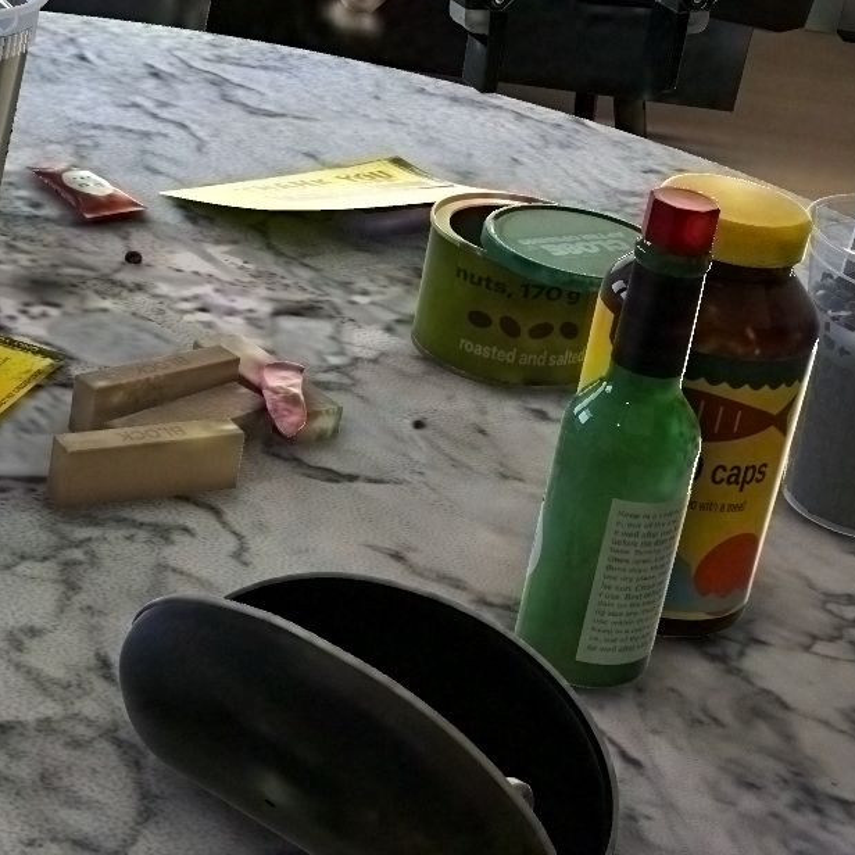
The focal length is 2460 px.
1. How wide is the wooden block located at <89, 472> from the gripper's point of view? In centimetres, please. Roughly is fine.
3
2. how long the wooden block located at <89, 472> is? In centimetres, please. Roughly is fine.
8
3. Which object has the greater depth, the black glasses case located at <292, 734> or the green bottle located at <646, 485>?
green bottle
